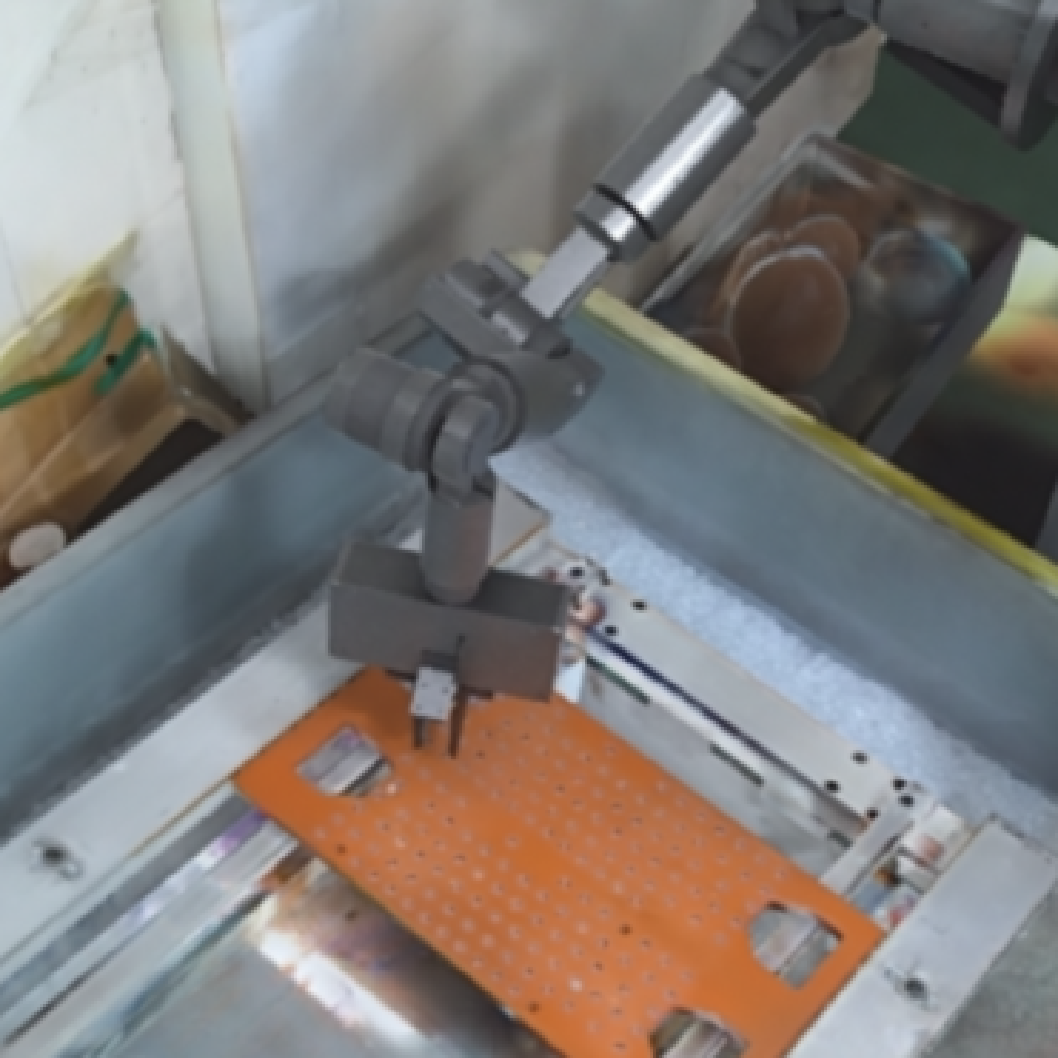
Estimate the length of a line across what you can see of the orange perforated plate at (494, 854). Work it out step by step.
Physical size ≈ 44.4 cm
Edges: (346, 684), (789, 1049)
Size in pixels = sqrt((789 - 346)^2 + (1049 - 684)^2) = 574 px
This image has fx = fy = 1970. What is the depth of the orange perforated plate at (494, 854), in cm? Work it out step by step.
Depth = focal length * physical size / size in pixels = 1970 * 44.4 / 574 = 152.4 cm
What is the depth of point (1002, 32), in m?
1.460
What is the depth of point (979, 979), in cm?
144.1
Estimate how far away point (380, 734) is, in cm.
154.7
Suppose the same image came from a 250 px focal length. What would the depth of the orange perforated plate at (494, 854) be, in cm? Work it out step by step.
Depth = focal length * physical size / size in pixels = 250 * 44.4 / 574 = 19.3 cm
